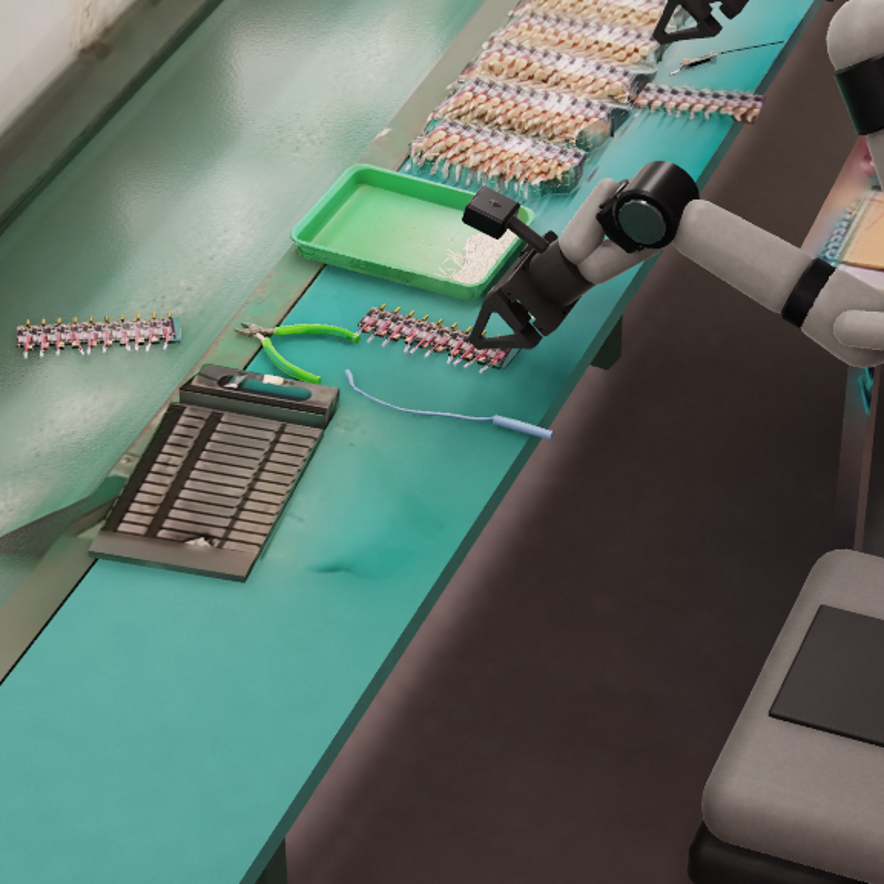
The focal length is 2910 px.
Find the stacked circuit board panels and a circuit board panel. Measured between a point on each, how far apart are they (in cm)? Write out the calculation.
Stacked circuit board panels: at (545, 109), depth ≈ 314.5 cm
Circuit board panel: at (448, 343), depth ≈ 286.6 cm
Offset across the image ≈ 28.6 cm
Depth offset = 314.5 - 286.6 = 27.9 cm
Total distance = √(offset across the image² + depth offset²) = √(28.6² + 27.9²) = 40.0 cm
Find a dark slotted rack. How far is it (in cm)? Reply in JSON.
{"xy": [197, 491], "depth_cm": 267.5}
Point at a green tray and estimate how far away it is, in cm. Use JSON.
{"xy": [389, 240], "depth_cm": 300.8}
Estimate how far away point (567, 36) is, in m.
3.281
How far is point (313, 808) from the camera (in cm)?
338.1
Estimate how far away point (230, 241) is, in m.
3.051
